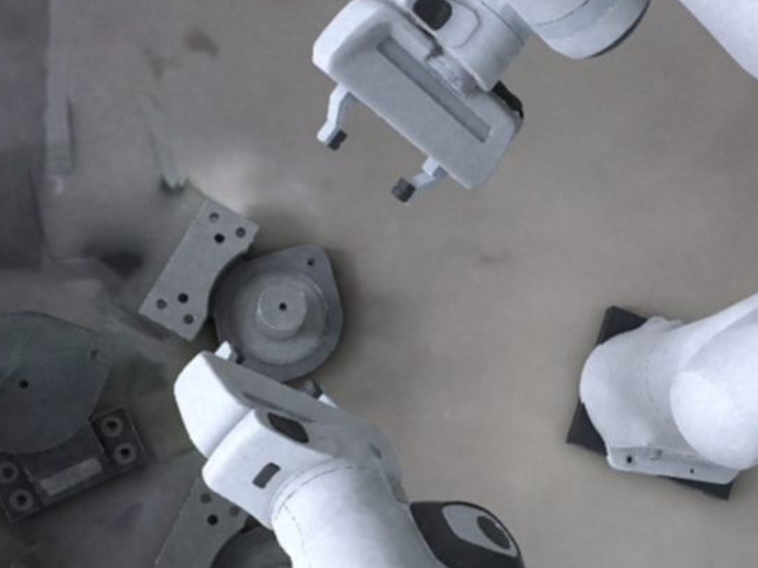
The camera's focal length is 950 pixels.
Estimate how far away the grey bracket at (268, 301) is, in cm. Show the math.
True size ~ 19.8 cm
Edge pixels: (171, 256), (339, 334)
Size in the image = sqrt((339 - 171)**2 + (334 - 256)**2) = 185 px
Distance from the camera = focal length * true size / size in the image = 950 * 19.8 / 185 = 101.7 cm
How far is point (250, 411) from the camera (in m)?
0.66
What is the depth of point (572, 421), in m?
1.11
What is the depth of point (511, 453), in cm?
109.3
